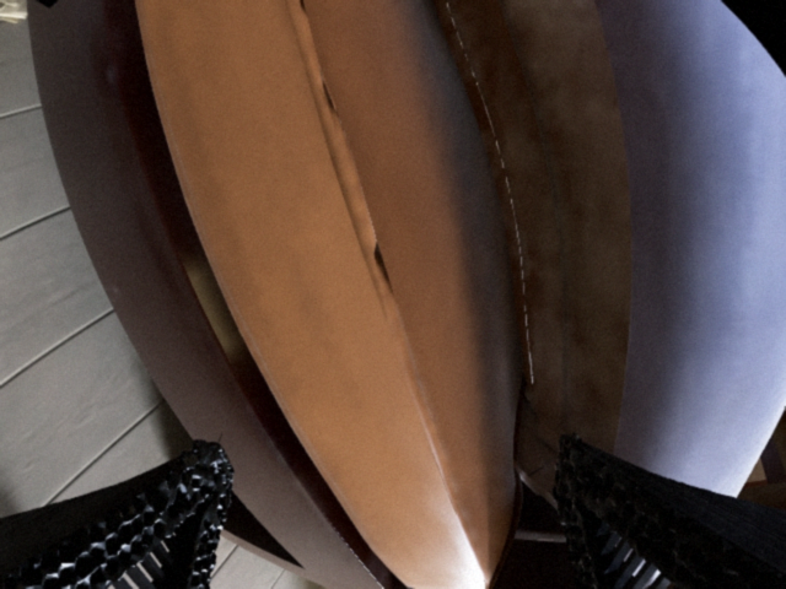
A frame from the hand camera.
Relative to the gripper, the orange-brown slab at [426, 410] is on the right.
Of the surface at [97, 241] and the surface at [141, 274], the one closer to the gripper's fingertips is the surface at [141, 274].
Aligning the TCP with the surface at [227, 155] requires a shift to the left.
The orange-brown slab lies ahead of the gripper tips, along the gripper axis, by 5.5cm.
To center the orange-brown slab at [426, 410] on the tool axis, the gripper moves 1.5cm right and 2.1cm down.
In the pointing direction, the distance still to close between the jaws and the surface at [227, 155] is 5.0cm.
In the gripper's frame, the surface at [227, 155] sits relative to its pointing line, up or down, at 8.1cm up.
